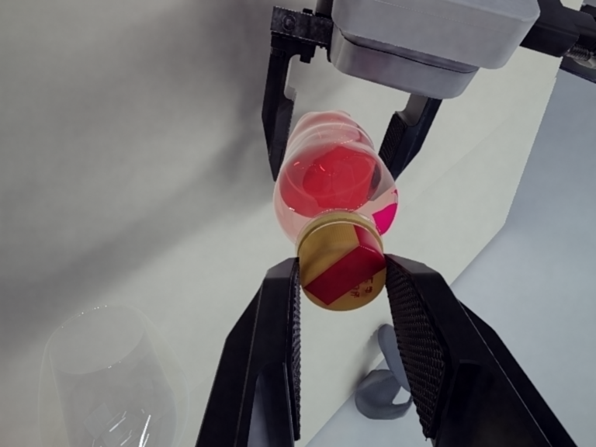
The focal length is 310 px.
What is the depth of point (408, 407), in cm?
49.6
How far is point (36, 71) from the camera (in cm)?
12.9
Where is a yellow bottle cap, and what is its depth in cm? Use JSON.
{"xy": [325, 279], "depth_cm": 9.9}
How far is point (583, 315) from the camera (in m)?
0.660
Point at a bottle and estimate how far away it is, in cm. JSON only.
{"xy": [329, 152], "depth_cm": 13.1}
